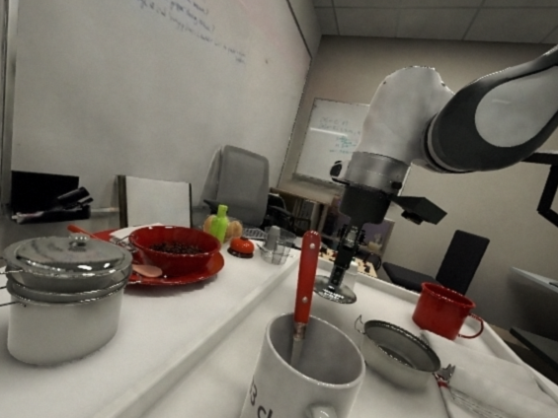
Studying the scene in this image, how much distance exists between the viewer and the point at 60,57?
2.813ft

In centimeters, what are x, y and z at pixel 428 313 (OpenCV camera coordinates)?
(28.9, 20.8, 46.6)

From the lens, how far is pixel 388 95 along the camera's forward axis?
0.359 m

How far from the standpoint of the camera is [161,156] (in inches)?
53.19

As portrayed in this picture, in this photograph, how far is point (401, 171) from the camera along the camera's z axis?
14.37 inches

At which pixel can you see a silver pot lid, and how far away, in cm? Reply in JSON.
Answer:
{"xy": [334, 296], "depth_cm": 39.2}

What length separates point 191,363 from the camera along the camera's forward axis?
0.232 metres

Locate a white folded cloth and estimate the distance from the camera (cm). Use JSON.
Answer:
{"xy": [517, 415], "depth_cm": 27.6}

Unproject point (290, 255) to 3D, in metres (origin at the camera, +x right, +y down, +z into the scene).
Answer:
(0.034, 0.149, 0.734)

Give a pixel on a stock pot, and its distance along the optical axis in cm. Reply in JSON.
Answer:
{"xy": [73, 327], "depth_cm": 20.8}

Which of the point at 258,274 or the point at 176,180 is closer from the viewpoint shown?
the point at 258,274

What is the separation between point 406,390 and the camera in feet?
0.960

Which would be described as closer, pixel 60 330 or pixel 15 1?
pixel 60 330

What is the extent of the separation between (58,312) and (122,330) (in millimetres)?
88

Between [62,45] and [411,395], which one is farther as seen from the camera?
[62,45]

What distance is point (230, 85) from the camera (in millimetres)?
1727

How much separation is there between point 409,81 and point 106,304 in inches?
18.06

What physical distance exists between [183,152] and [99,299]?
4.627 ft

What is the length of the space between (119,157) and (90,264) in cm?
113.4

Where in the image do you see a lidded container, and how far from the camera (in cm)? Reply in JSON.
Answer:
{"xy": [91, 284], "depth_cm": 21.4}

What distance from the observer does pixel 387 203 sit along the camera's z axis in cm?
38.1
